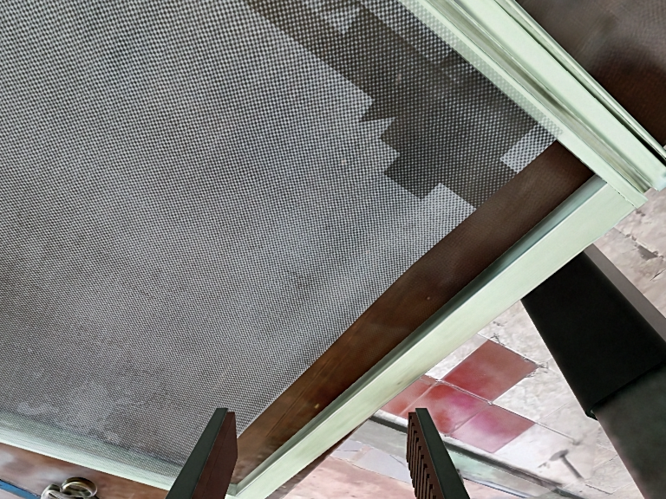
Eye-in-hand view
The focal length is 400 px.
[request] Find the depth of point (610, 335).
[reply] 635 mm
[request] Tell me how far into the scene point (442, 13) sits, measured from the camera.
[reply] 262 mm
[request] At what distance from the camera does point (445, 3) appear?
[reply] 259 mm
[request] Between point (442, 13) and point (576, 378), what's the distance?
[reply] 628 mm
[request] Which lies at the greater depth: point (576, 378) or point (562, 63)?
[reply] point (576, 378)
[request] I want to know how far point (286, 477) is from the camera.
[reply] 588 mm
